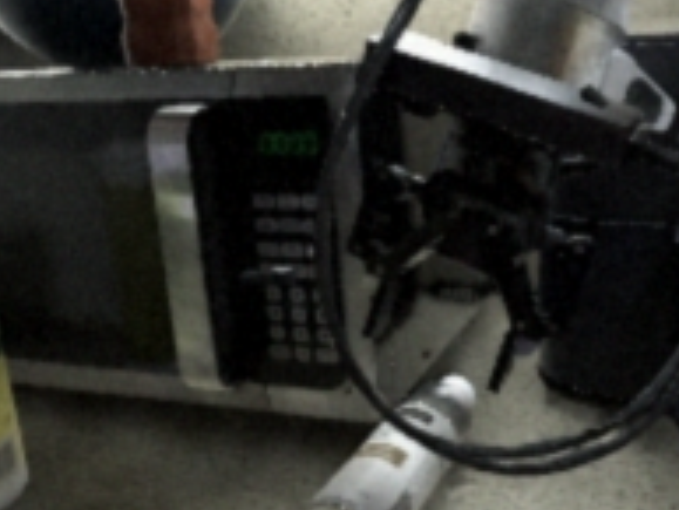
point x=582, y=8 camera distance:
15 inches
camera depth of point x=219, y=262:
23 inches
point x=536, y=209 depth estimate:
17 inches
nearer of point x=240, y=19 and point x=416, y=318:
Point x=416, y=318
